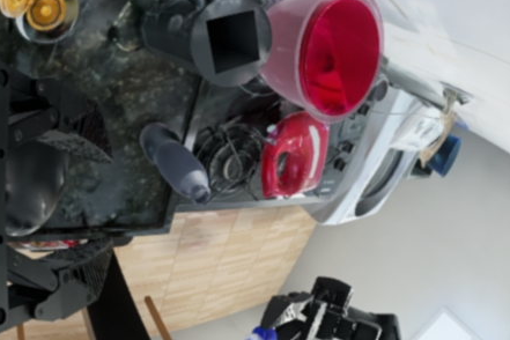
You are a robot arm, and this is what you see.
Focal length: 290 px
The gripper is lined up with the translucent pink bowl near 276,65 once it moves 147 millimeters right and 186 millimeters up.
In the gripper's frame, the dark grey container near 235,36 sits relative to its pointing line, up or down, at 205 millimeters up.
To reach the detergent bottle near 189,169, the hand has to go right.
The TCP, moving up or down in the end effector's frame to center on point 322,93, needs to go 185 millimeters up.
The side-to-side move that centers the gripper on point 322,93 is 239 millimeters right.
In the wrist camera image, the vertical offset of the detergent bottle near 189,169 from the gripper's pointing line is 43 millimeters up.
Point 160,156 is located 240 millimeters from the end effector's fingertips.
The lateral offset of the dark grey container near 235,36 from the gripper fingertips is 91 millimeters right.
